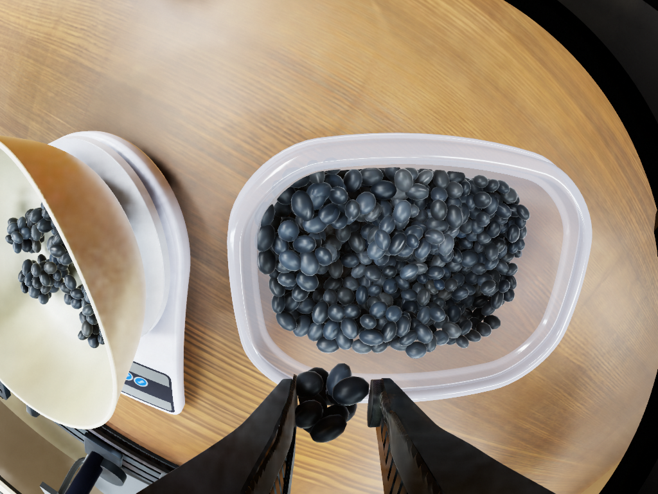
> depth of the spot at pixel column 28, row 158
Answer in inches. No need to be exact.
about 3 in
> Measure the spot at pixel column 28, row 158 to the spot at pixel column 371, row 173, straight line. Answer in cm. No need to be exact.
about 15 cm
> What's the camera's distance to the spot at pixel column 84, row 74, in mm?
about 155 mm
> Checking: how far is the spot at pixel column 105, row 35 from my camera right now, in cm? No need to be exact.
about 15 cm
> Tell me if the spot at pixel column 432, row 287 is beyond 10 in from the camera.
no
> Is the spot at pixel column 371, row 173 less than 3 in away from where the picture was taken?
no
